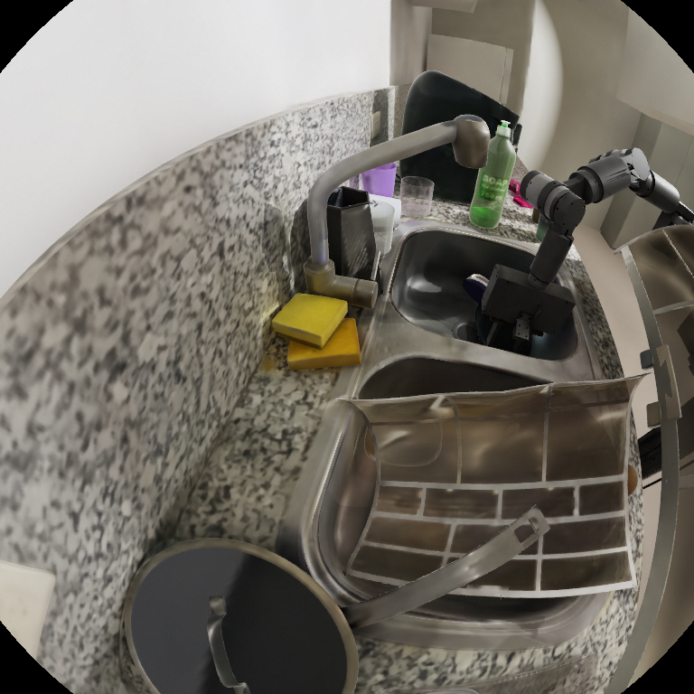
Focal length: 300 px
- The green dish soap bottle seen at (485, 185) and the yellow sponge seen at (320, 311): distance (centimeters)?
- about 53.1 centimetres
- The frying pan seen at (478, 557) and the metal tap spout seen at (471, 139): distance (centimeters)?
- about 40.5 centimetres
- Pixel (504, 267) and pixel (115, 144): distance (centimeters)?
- about 54.6 centimetres
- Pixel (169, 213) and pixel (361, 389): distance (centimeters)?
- about 31.7 centimetres
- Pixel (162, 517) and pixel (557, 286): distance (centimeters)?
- about 67.6 centimetres
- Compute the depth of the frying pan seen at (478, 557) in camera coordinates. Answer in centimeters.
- about 19.7 centimetres
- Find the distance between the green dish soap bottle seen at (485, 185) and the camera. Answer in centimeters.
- about 60.4 centimetres
